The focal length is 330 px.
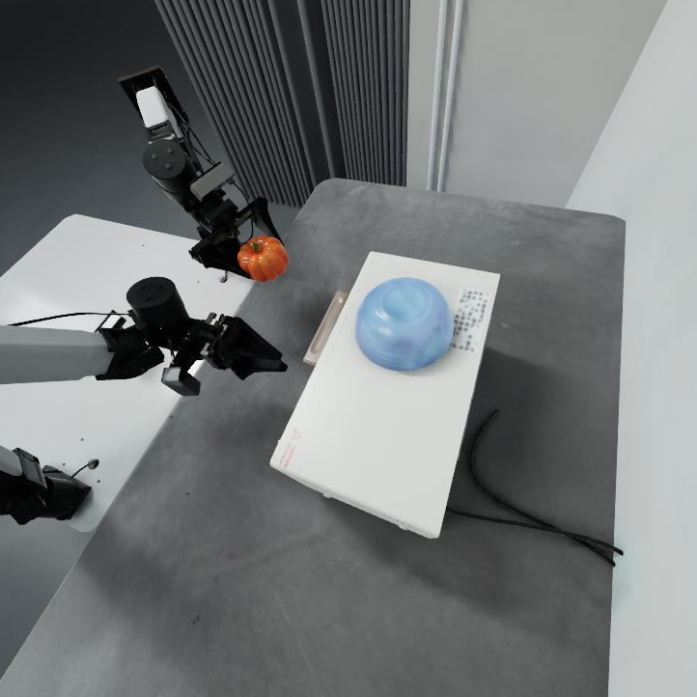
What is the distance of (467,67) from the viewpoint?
46.29 inches

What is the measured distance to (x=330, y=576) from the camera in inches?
19.76

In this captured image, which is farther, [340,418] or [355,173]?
[355,173]

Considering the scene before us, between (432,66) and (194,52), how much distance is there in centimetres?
110.1

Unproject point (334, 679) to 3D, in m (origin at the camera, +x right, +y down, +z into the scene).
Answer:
(-0.018, 0.438, 0.446)

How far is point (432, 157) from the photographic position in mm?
1480

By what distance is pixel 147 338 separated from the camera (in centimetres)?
47.3

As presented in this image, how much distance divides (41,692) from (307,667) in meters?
0.389

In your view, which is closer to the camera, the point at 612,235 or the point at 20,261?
the point at 612,235

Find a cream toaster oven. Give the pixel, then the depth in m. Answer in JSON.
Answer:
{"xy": [346, 408], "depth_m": 0.412}

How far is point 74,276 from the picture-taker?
0.896 meters

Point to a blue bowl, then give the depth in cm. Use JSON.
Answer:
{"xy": [408, 335], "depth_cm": 39.2}

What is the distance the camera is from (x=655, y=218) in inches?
24.21

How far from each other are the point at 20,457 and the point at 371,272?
0.598 meters

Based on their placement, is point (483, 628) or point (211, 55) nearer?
point (483, 628)

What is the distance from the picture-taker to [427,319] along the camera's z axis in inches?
15.48

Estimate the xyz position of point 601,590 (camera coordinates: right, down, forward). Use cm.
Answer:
(34.2, 32.6, 45.1)

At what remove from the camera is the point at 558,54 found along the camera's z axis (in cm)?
106.0

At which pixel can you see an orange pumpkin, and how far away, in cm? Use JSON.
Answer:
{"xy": [254, 257], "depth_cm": 55.0}

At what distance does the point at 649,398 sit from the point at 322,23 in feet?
5.449
